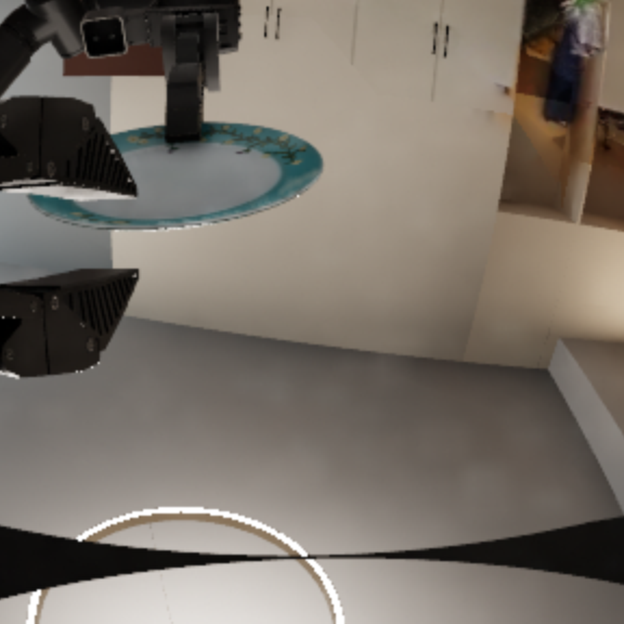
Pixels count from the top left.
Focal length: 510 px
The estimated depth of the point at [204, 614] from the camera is 1.4 meters.
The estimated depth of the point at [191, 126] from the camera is 0.4 meters.
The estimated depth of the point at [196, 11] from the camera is 0.4 meters.
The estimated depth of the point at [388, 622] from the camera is 1.4 meters.
